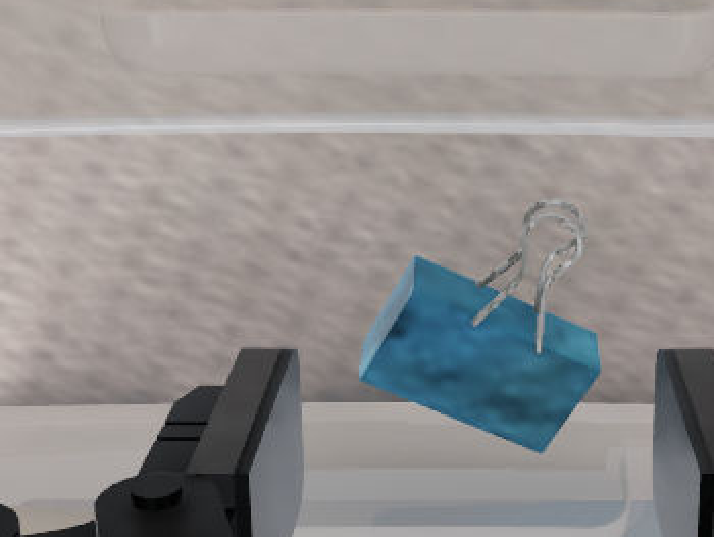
camera range to point (539,448) (cm) = 21.1
point (272,458) z distance from camera (cm) = 17.2
point (272,458) → point (529,413) length (cm) = 4.9
measured depth of point (433,368) (cm) = 20.4
viewer distance to point (529,413) (cm) = 20.8
real distance point (470,393) to point (539,388) (cm) = 1.0
